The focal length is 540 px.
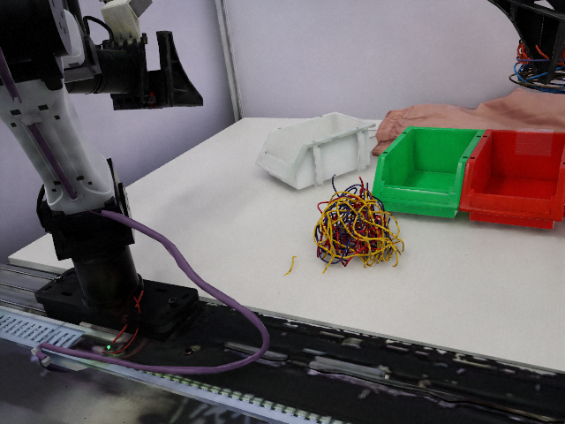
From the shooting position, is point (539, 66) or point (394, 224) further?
point (394, 224)

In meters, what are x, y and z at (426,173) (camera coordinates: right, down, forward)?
(0.236, -0.063, 0.877)

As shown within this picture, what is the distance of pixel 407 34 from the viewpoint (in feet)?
3.68

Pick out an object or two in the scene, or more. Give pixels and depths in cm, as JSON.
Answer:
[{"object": "white bin", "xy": [292, 150], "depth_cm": 97.7}, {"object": "green bin", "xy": [436, 160], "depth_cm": 86.6}, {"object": "red bin", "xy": [511, 184], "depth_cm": 80.2}]

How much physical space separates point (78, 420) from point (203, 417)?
0.381ft

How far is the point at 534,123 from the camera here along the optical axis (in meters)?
0.98

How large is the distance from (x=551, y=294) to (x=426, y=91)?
27.17 inches

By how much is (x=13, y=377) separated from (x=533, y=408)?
491 millimetres

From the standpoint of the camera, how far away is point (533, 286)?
0.58 meters

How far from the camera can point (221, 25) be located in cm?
126.5

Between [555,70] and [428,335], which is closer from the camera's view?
[428,335]

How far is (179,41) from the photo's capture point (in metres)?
1.16

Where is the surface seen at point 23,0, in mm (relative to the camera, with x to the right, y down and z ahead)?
(-163, -133, 337)

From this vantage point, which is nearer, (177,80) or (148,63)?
(177,80)

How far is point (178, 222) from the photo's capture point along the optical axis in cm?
83.9

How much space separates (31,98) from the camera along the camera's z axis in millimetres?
398

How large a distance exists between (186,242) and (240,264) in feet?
0.38

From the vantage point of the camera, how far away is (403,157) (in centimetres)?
83.4
